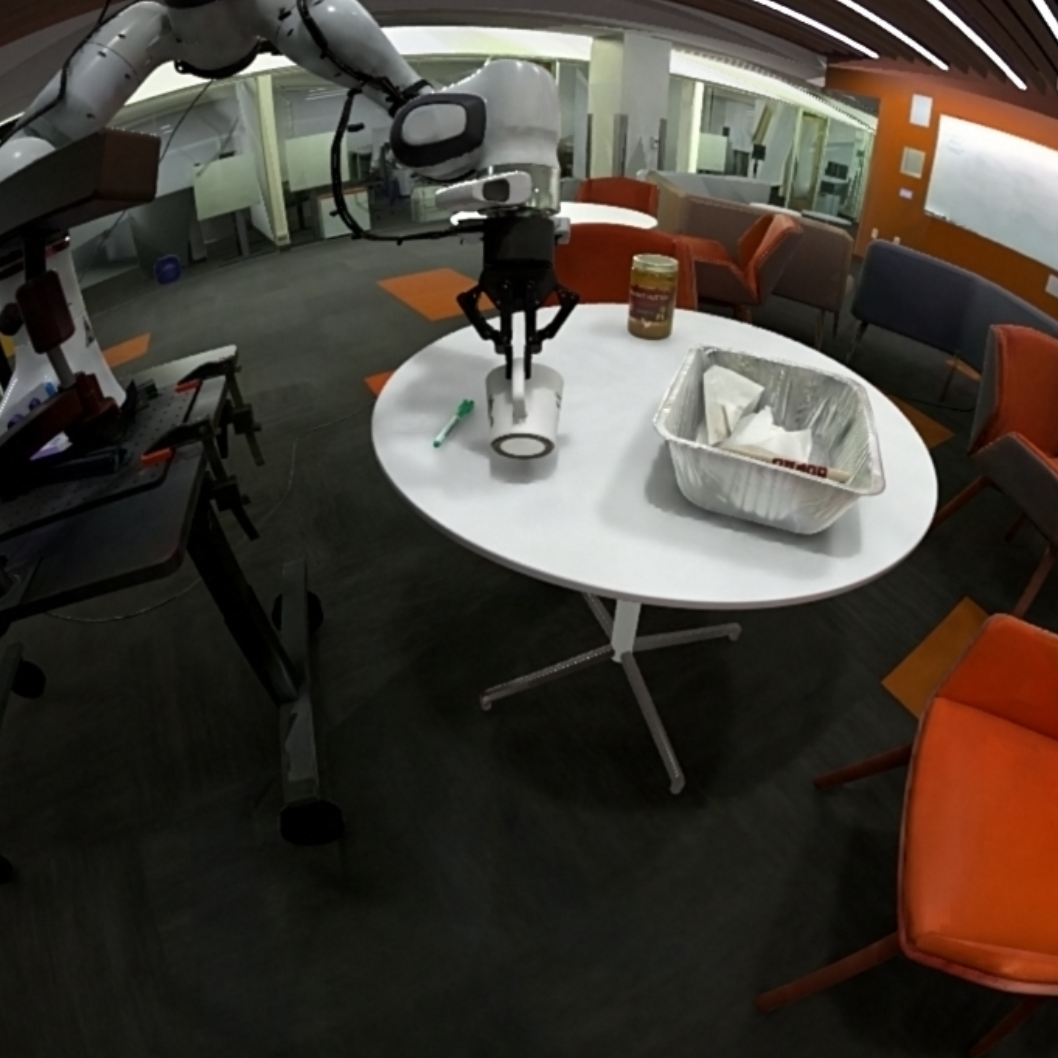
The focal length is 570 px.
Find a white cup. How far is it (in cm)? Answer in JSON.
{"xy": [536, 431], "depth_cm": 62.1}
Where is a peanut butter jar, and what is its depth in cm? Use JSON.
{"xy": [656, 303], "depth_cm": 96.8}
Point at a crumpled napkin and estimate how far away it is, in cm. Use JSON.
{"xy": [743, 396], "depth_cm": 73.9}
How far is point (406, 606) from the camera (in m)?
1.537
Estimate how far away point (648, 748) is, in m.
1.247
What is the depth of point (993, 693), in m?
0.752
